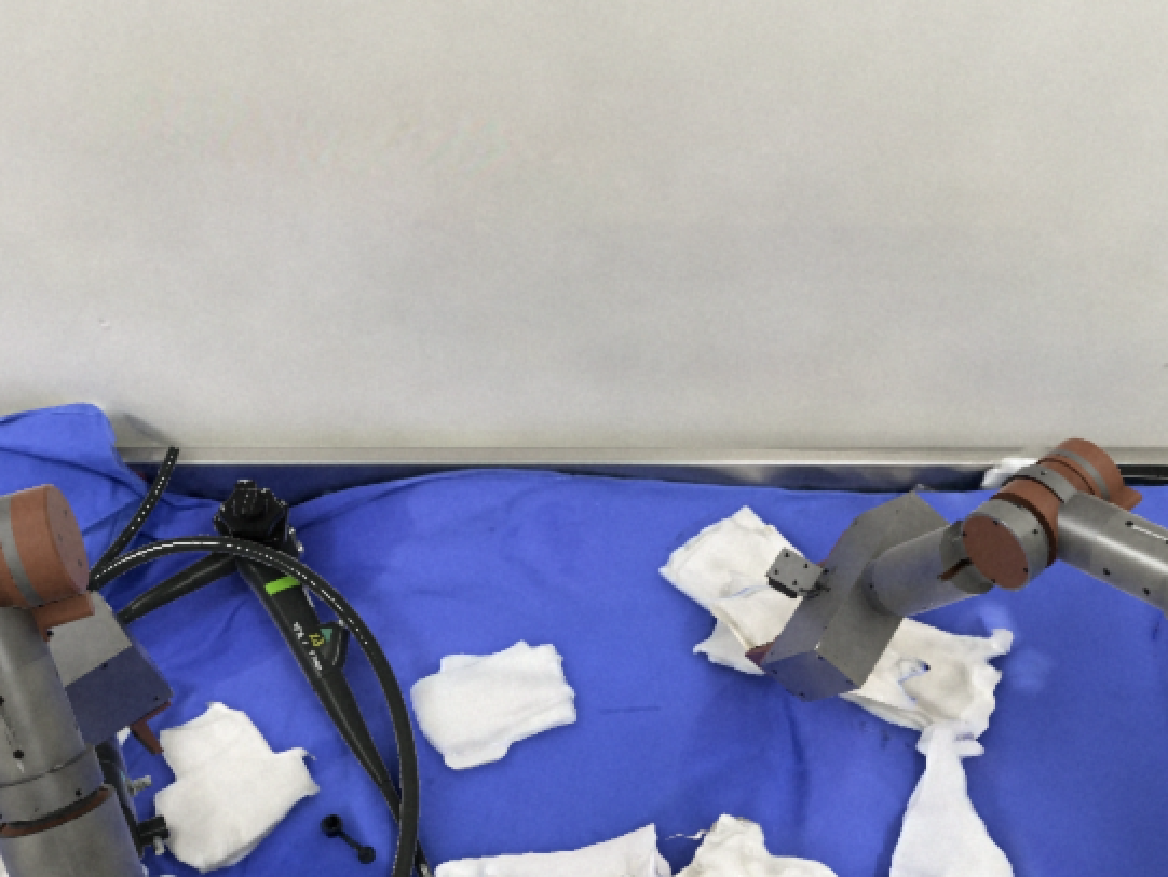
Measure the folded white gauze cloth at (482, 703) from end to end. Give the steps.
Actual span: about 11.6 cm
Endpoints: (418, 725), (563, 677)
Apparent span = sqrt((563 - 418)^2 + (725 - 677)^2) = 153 px
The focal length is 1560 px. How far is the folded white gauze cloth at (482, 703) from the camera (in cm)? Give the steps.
Distance = focal length * actual span / apparent span = 1560 * 11.6 / 153 = 118.3 cm
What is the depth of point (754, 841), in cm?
106.4
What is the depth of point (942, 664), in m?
1.237
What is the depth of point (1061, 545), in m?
0.947
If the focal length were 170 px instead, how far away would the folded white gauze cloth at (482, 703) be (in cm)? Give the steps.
Distance = focal length * actual span / apparent span = 170 * 11.6 / 153 = 12.9 cm
